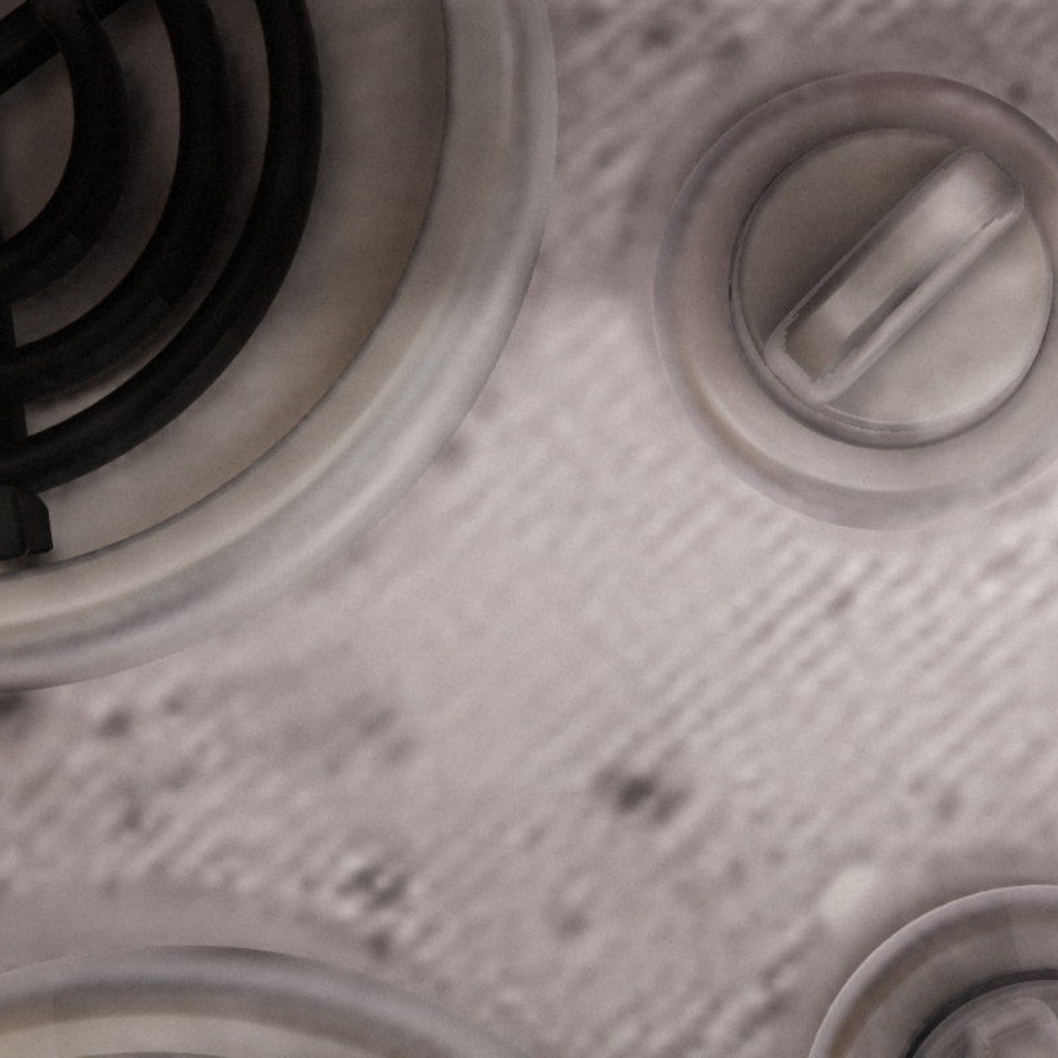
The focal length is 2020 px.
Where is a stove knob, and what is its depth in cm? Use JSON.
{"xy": [849, 253], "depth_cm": 21.6}
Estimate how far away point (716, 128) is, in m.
0.24
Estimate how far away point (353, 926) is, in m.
0.23
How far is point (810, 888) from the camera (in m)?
0.23
